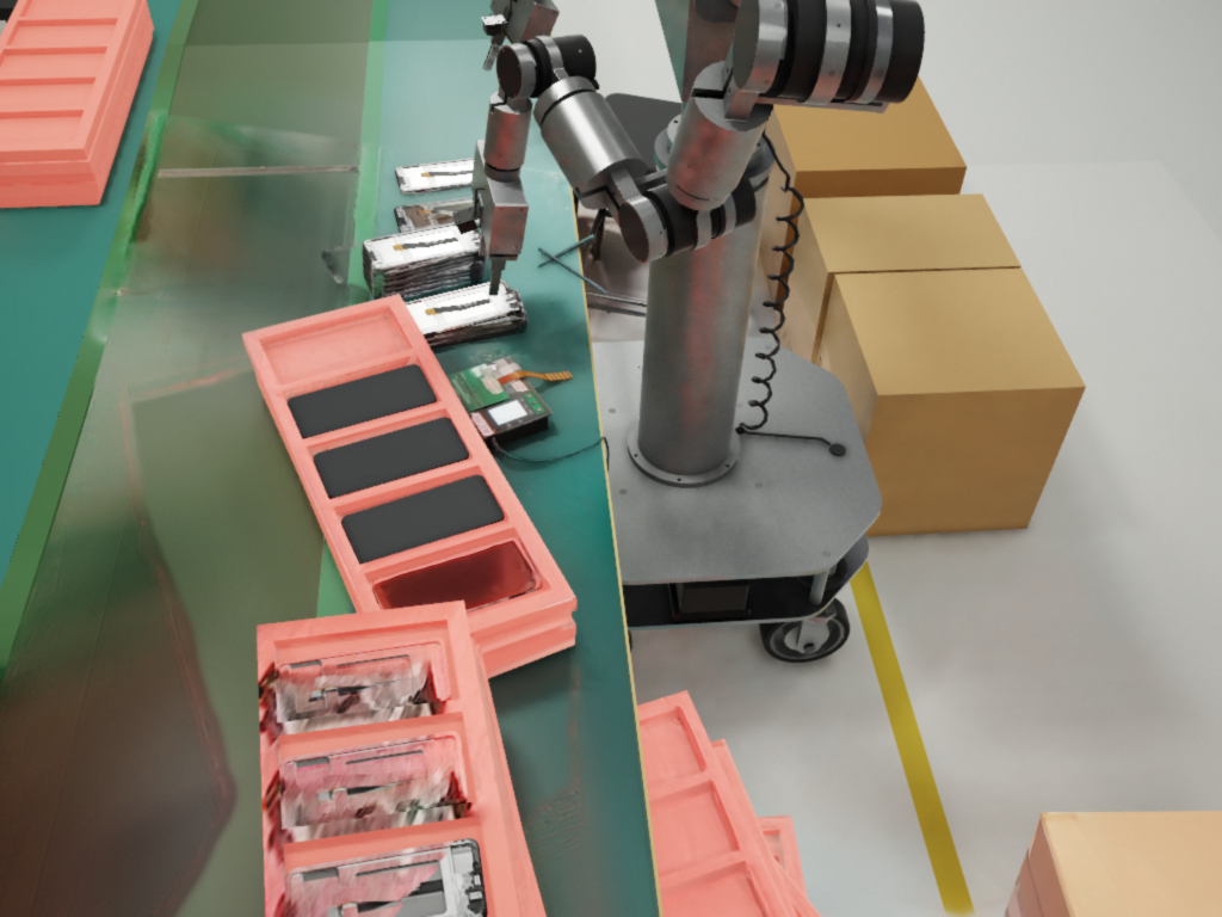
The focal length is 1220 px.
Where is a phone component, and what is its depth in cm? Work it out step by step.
Position in the image: (395, 669)
Endpoints: (276, 691), (448, 668)
Span in pixels = sqrt((448 - 276)^2 + (691 - 668)^2) = 174 px
Actual span: about 15.2 cm
Distance from the camera = focal length * actual span / span in pixels = 1220 * 15.2 / 174 = 106.6 cm
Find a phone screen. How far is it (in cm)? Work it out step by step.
Position in the image: (307, 412)
Endpoints: (293, 419), (428, 382)
Span in pixels = sqrt((428 - 293)^2 + (419 - 382)^2) = 140 px
Actual span: about 16.6 cm
Distance from the camera = focal length * actual span / span in pixels = 1220 * 16.6 / 140 = 144.7 cm
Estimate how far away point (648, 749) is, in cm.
146.8
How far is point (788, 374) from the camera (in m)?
2.230
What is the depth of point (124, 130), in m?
2.037
